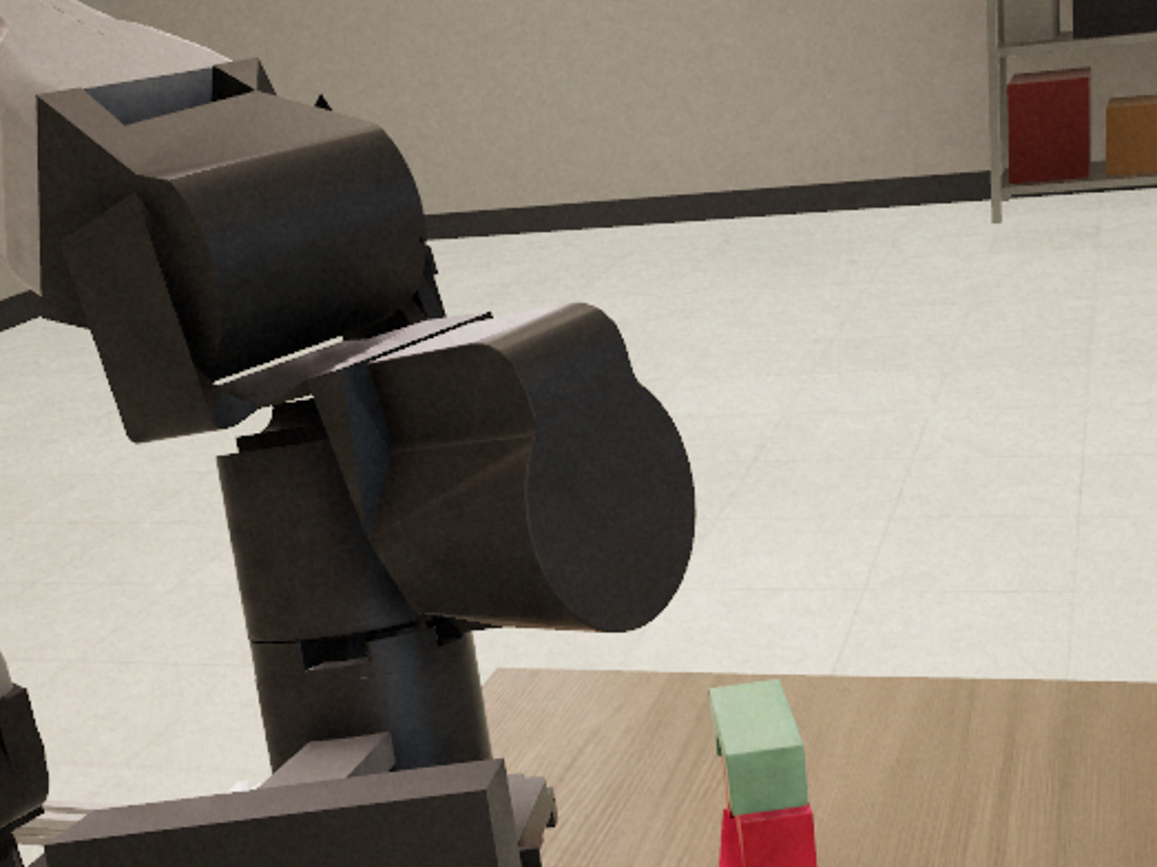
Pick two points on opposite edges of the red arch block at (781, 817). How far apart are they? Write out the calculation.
Physical span ≈ 3.1 cm
Endpoints: (737, 825), (813, 813)
Apparent span = sqrt((813 - 737)^2 + (825 - 813)^2) = 77 px
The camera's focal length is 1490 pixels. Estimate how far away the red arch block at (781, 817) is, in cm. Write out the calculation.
Distance = focal length * physical span / apparent span = 1490 * 3.1 / 77 = 60.0 cm
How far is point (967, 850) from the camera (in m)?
0.671
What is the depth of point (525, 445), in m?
0.305
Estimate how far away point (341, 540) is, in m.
0.356
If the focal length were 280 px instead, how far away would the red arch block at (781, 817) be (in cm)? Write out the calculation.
Distance = focal length * physical span / apparent span = 280 * 3.1 / 77 = 11.3 cm
